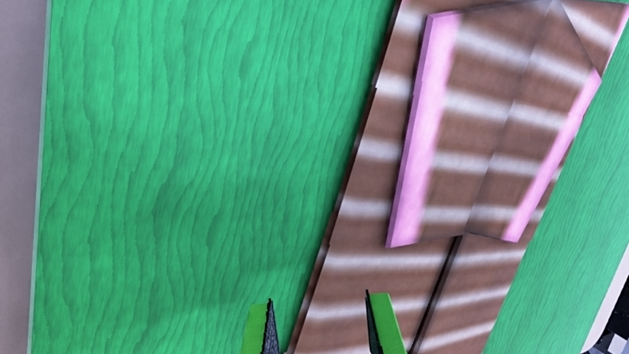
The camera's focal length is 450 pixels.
Determine whether the spot at (246, 258) is within 0.09 m of the end-effector fingertips.
Answer: yes
How much do the fingers need to go left or right to get in line with the spot at (369, 87) in meters?
Answer: right by 0.019
Compute the distance along the gripper's forward axis from the finger tips to the spot at (369, 87). Measure in meters. Digits only.
Answer: 0.054
